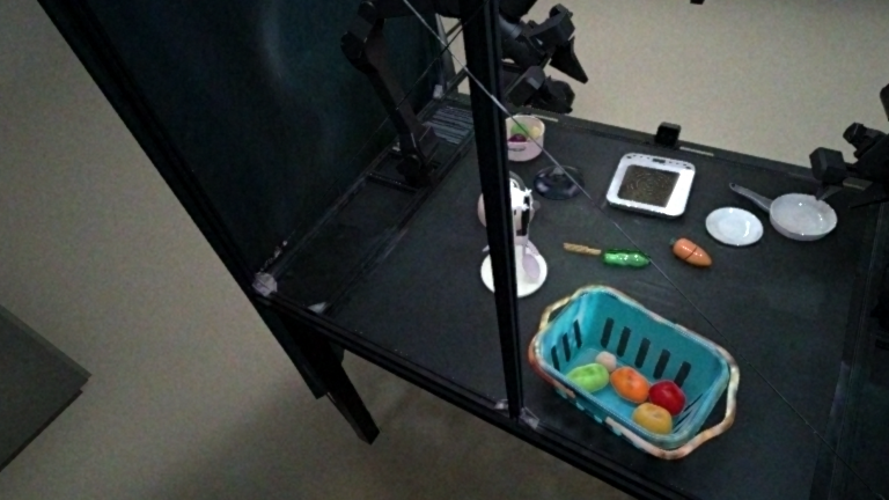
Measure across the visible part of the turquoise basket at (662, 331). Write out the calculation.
Physical span ≈ 18.4 cm
Edge pixels: (605, 426), (664, 319)
Span in the image = √((664 - 605)² + (426 - 319)²) = 122 px
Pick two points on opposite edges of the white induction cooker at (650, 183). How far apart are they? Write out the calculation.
Physical span ≈ 14.9 cm
Edge pixels: (614, 176), (688, 192)
Span in the image = √((688 - 614)² + (192 - 176)²) = 76 px
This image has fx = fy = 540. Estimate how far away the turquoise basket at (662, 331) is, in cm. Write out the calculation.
Depth = focal length × physical span / span in the image = 540 × 18.4 / 122 = 81.4 cm
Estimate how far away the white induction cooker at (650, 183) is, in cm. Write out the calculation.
Depth = focal length × physical span / span in the image = 540 × 14.9 / 76 = 105.9 cm
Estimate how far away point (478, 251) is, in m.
1.113
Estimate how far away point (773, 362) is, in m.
0.868
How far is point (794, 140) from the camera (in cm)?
227.3
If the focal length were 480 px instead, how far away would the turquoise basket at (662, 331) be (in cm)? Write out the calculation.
Depth = focal length × physical span / span in the image = 480 × 18.4 / 122 = 72.4 cm
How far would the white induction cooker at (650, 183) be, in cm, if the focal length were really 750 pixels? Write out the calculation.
Depth = focal length × physical span / span in the image = 750 × 14.9 / 76 = 147.0 cm
